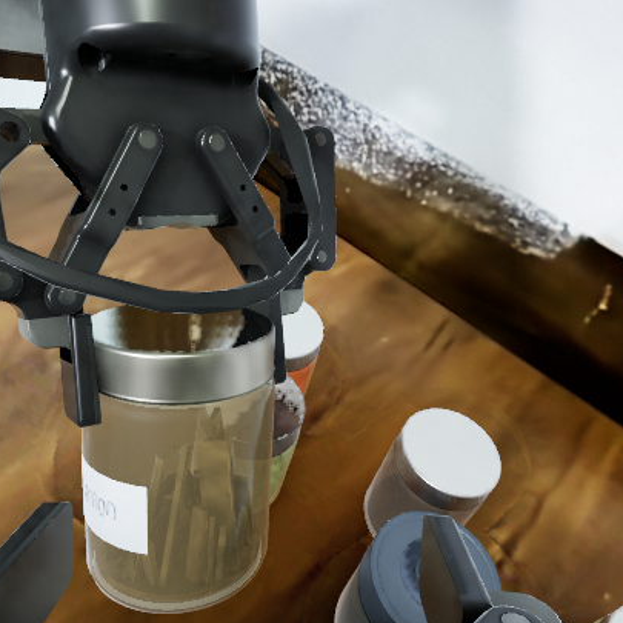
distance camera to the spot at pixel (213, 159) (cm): 21
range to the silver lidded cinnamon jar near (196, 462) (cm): 20
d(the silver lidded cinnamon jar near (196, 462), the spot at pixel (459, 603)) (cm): 11
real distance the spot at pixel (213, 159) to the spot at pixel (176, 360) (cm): 7
